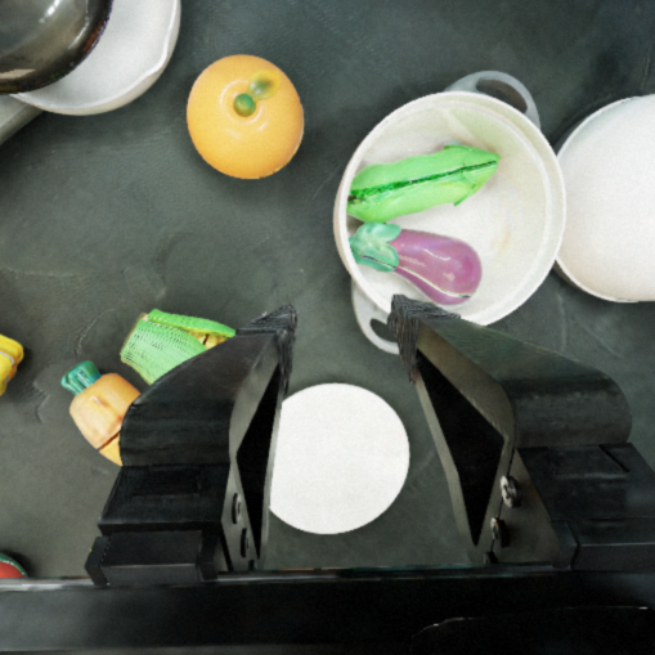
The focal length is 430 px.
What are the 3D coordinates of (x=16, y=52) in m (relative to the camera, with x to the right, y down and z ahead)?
(-0.141, -0.125, 0.177)

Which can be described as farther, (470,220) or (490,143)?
(470,220)

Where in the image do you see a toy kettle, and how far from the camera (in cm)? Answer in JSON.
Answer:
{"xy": [610, 152], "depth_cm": 22.8}

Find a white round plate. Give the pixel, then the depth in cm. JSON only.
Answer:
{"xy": [326, 490], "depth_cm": 29.0}

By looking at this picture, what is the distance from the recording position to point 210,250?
25.0cm

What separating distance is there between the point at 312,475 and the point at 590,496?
23.5cm

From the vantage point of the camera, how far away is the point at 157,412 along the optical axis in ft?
0.25

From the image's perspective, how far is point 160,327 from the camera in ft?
0.72

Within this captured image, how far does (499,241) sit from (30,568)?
35.8 centimetres

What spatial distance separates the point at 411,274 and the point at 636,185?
119 millimetres

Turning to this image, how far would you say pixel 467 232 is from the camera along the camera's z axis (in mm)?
269

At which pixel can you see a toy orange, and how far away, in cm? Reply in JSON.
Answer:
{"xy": [223, 111], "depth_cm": 18.8}

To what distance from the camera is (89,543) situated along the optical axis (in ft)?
0.91

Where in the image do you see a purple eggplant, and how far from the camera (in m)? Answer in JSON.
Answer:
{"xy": [438, 254], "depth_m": 0.234}

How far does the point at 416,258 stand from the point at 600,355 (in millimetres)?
163

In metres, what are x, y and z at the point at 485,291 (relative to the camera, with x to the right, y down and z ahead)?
(0.091, -0.023, 0.250)

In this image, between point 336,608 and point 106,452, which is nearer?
point 336,608

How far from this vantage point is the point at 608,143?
0.23 meters

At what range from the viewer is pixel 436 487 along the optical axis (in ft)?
1.00

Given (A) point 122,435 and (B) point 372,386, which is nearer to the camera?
(A) point 122,435

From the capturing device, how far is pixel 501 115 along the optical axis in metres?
0.21
